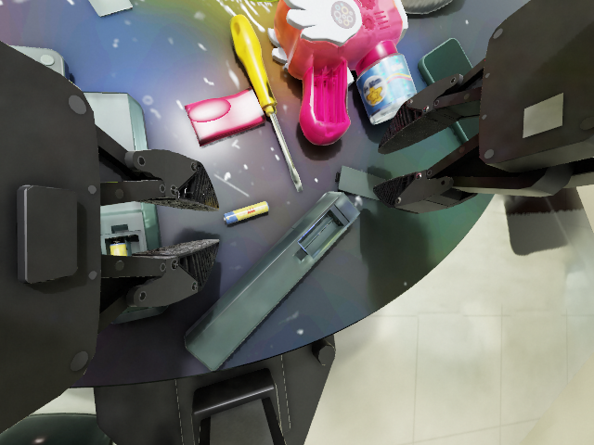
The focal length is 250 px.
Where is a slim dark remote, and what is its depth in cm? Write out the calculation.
Location: (222, 324)
Edges: (194, 356), (350, 201)
Size in the image = √((350 - 194)² + (356 - 201)²) = 220 px
True size ≈ 20.1 cm
Depth = focal length · true size / size in the image = 250 · 20.1 / 220 = 22.8 cm
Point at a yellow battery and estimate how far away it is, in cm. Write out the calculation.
Location: (259, 209)
Edges: (224, 219), (268, 205)
Size in the image = √((268 - 224)² + (219 - 205)²) = 46 px
True size ≈ 4.4 cm
Depth = focal length · true size / size in the image = 250 · 4.4 / 46 = 23.9 cm
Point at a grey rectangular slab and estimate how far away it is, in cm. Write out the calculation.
Location: (356, 185)
Edges: (356, 194), (363, 172)
Size in the image = √((363 - 356)² + (194 - 172)²) = 23 px
True size ≈ 2.8 cm
Depth = focal length · true size / size in the image = 250 · 2.8 / 23 = 30.4 cm
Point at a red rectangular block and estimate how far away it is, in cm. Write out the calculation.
Location: (207, 118)
Edges: (192, 126), (258, 102)
Size in the image = √((258 - 192)² + (126 - 102)²) = 70 px
True size ≈ 6.9 cm
Depth = focal length · true size / size in the image = 250 · 6.9 / 70 = 24.6 cm
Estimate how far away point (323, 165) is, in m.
0.279
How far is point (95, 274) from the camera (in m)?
0.069
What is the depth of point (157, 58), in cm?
23.3
